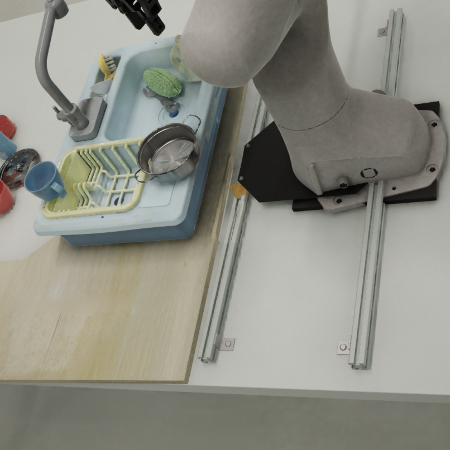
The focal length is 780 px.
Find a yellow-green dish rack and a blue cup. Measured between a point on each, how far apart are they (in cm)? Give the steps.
Yellow-green dish rack: at (72, 180), depth ≈ 127.8 cm
Blue cup: at (53, 183), depth ≈ 121.6 cm
Gap in the image plane ≈ 2.4 cm
Depth gap = 127.8 - 121.6 = 6.2 cm
Total distance = sqrt(gap in the image plane^2 + depth gap^2) = sqrt(2.4^2 + 6.2^2) = 6.6 cm
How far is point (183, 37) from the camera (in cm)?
88.6
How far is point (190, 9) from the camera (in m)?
1.573
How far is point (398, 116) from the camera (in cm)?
105.8
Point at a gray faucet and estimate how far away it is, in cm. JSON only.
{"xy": [86, 123], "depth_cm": 130.3}
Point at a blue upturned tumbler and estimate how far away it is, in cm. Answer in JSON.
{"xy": [4, 152], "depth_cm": 154.2}
